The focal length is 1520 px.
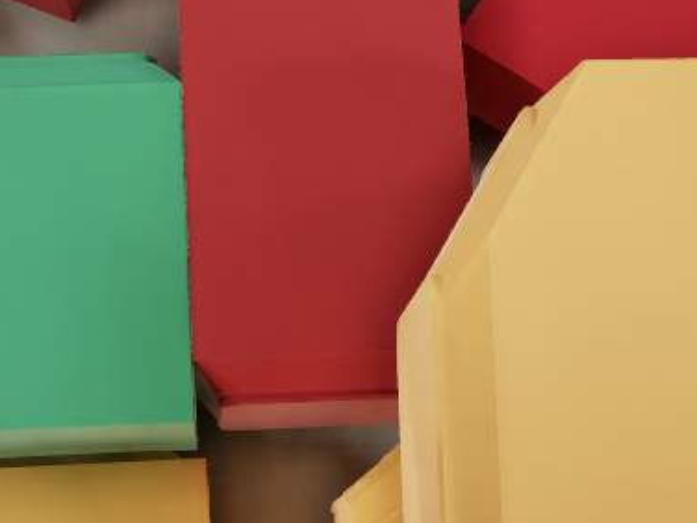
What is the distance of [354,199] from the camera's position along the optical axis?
16.7 cm

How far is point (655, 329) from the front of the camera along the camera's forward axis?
13.4 cm

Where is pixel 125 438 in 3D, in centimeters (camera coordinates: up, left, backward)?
(-2.0, 2.6, -17.3)

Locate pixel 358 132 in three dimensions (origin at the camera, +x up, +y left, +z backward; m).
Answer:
(0.014, -0.001, -0.169)

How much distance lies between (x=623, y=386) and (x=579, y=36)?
62 millimetres

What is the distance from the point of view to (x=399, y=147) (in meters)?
0.17

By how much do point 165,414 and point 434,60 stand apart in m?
0.05

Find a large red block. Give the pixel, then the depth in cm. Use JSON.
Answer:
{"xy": [297, 288], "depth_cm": 16.5}

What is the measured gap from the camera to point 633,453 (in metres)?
0.13

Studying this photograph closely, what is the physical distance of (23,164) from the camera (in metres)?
0.17

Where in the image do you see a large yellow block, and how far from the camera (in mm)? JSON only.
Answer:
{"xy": [625, 460], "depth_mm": 132}

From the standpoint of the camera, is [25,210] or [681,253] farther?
[25,210]

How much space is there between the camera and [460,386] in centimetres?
13.4

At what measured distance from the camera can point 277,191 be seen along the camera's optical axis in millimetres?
167

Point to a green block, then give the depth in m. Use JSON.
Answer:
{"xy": [23, 279], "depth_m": 0.162}

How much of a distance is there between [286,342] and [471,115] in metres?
0.06

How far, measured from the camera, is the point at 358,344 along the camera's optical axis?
6.46 inches

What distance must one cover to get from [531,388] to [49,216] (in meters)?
0.06
